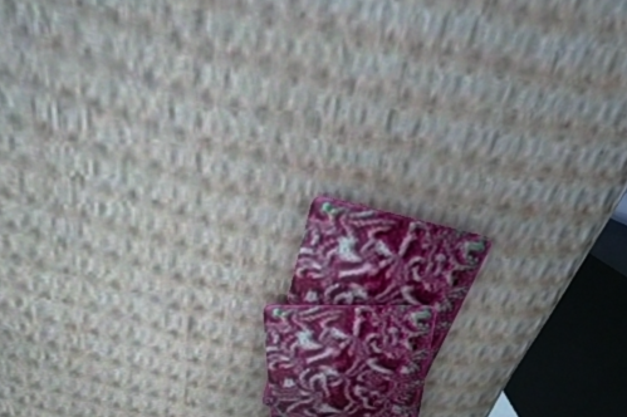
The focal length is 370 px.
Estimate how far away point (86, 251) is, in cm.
11.7
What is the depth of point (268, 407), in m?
0.148
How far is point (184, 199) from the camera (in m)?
0.110
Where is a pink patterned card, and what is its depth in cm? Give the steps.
Position in the image: (362, 410)
Edges: (269, 389), (423, 389)
Size in pixels = 423 − 269 = 154 px
Physical size ≈ 5.7 cm
Depth = focal length × physical size / size in pixels = 370 × 5.7 / 154 = 13.7 cm
